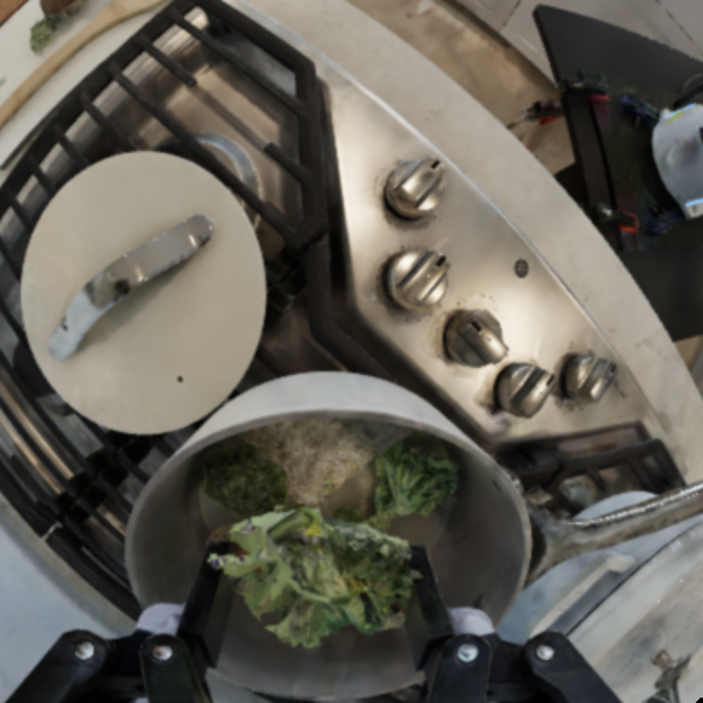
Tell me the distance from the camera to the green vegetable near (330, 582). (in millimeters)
95
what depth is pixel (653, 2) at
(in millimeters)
504
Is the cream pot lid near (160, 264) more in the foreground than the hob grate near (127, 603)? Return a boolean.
true
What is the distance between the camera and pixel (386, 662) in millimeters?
200
